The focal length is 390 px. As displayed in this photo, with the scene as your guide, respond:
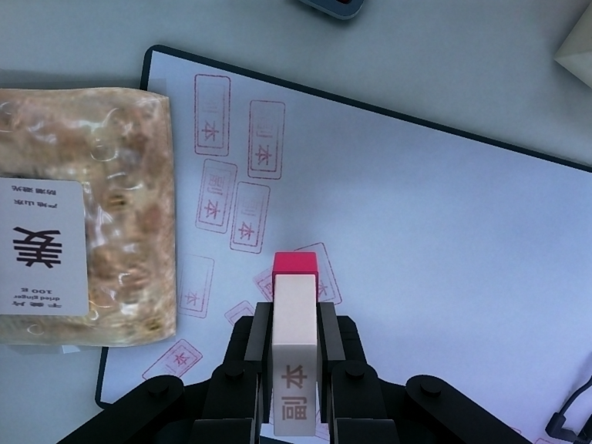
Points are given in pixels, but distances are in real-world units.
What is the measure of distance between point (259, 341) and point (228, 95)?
0.12 metres

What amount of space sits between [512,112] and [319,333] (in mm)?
154

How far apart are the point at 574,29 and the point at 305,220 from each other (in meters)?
0.15

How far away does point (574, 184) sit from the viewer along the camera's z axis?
7.82 inches

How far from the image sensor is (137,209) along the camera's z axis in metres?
0.19

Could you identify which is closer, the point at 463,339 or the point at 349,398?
the point at 349,398

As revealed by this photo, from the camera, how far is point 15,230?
0.18 m

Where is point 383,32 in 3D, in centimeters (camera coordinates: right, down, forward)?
(4.2, -9.0, 18.6)

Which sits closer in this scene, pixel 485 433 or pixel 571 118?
pixel 485 433

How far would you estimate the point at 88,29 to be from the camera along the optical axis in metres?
0.19

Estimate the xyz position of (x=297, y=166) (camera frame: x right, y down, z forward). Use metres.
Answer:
(0.001, -0.028, 0.200)

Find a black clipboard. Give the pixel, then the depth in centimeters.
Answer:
(504,145), 19.5 centimeters

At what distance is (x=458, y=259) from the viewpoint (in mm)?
212

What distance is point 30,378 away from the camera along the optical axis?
0.818ft

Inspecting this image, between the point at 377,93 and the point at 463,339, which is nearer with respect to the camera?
the point at 377,93

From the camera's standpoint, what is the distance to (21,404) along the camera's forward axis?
0.26m

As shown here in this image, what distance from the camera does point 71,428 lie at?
0.26 m

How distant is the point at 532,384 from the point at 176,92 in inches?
10.31
